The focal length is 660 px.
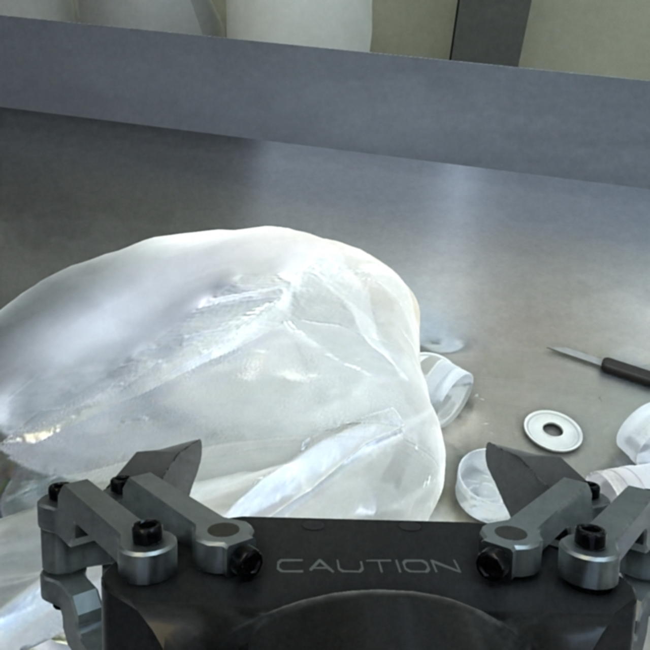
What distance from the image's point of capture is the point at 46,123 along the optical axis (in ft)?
4.08

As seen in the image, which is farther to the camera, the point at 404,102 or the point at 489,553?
the point at 404,102

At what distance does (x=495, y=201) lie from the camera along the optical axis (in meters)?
1.05

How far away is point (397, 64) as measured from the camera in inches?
42.69

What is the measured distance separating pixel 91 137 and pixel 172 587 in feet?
4.01

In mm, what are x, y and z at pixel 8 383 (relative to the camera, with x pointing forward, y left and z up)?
(513, 247, -45)

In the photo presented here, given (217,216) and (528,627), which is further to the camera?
(217,216)

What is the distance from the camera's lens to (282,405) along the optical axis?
0.39m

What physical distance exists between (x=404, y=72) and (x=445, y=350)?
0.57 meters

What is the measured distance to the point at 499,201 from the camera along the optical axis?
104.6 cm

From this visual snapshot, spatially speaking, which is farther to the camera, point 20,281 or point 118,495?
point 20,281

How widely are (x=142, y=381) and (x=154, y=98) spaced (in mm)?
920

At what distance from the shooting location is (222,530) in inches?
4.65

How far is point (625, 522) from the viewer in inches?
4.90

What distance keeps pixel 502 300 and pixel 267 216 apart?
368mm

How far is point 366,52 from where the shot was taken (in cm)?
108.5

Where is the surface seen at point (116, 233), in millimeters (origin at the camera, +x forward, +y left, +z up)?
(916, 291, 127)
